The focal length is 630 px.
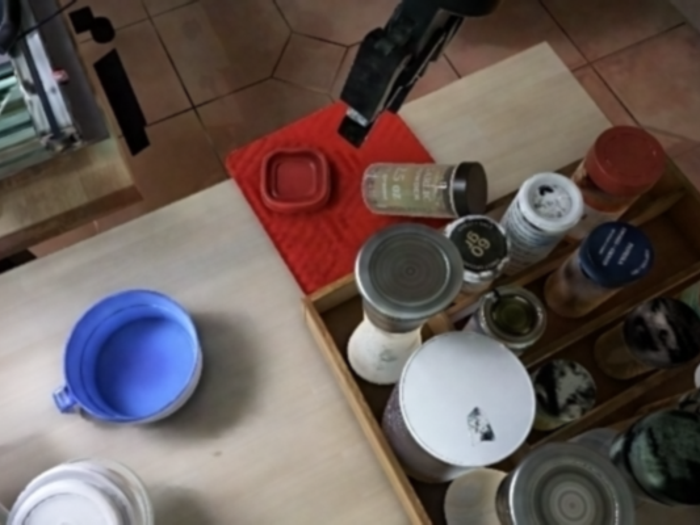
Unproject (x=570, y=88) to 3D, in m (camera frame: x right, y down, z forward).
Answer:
(0.233, -0.184, 0.674)

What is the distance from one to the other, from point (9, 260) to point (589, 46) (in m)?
1.675

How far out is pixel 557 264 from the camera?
57.0 cm

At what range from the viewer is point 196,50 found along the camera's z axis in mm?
1799

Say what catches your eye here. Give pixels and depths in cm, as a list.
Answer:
- spice jar (418, 181): 54.1 cm
- tall flared container (415, 256): 38.1 cm
- blue cup (155, 376): 54.1 cm
- small red lid (309, 184): 61.2 cm

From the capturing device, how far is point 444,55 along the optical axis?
1.814 meters

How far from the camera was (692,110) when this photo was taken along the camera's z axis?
1764 millimetres

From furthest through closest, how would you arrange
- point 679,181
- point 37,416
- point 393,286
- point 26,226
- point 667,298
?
point 26,226
point 679,181
point 37,416
point 667,298
point 393,286

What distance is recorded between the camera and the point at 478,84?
673mm

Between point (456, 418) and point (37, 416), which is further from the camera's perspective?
point (37, 416)

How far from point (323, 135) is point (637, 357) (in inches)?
13.92

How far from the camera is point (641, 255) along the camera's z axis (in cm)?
47.6

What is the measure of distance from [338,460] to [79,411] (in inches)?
8.88

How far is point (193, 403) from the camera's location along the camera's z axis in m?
0.538

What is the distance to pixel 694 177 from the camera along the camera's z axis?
1683mm

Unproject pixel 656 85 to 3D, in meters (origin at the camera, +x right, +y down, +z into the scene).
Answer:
(0.857, -0.495, 1.793)

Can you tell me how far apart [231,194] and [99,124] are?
0.201 m

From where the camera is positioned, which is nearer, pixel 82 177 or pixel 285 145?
pixel 285 145
